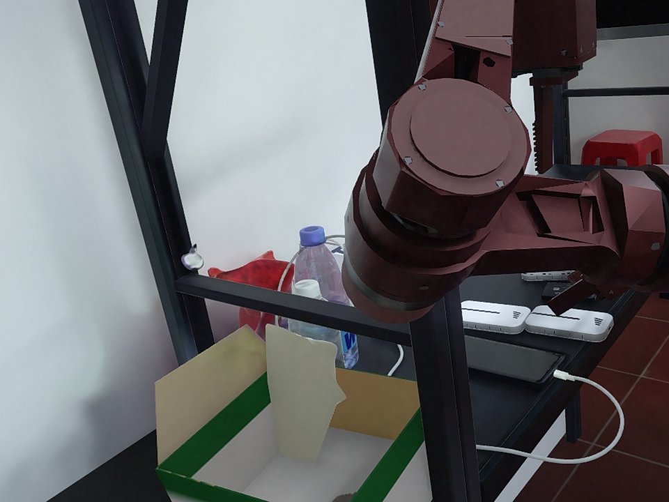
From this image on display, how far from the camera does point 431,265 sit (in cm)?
33.7

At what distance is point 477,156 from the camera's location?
0.950 ft

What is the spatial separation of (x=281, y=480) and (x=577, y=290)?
41.8 centimetres

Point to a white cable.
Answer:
[591, 458]

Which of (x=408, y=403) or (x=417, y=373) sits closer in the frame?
(x=417, y=373)

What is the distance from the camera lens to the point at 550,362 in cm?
82.2

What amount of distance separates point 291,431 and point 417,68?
0.414 meters

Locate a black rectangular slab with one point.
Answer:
(501, 360)

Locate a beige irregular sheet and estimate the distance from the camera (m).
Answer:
[306,374], 0.705 m

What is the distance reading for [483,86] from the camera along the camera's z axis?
0.311 m

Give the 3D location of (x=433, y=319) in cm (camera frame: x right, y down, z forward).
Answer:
(8.2, 5.7, 56.5)

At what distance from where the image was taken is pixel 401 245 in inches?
12.87

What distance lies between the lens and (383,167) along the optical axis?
0.304 meters

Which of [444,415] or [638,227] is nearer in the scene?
[638,227]

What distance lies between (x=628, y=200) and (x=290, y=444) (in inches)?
19.53

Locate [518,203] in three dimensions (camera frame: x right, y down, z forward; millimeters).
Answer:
(100, -26, 369)

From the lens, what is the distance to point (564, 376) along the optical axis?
2.609ft

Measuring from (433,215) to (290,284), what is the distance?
2.027ft

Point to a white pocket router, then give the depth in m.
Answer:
[593, 327], 0.870 m

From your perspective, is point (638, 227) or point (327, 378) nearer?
point (638, 227)

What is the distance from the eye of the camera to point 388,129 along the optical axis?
0.293 m
